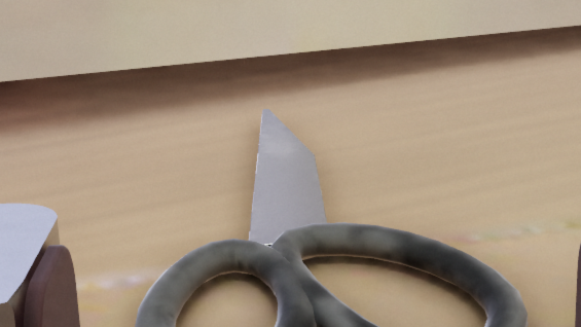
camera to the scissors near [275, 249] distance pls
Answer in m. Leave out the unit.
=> 0.227
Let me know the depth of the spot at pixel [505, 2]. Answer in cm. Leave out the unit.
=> 34.6
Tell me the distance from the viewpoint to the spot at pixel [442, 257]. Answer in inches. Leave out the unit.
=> 8.8
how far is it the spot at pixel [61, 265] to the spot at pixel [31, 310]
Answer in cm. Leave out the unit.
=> 1.7
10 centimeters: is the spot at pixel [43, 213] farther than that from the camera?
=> Yes
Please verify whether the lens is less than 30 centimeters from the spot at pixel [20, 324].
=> Yes
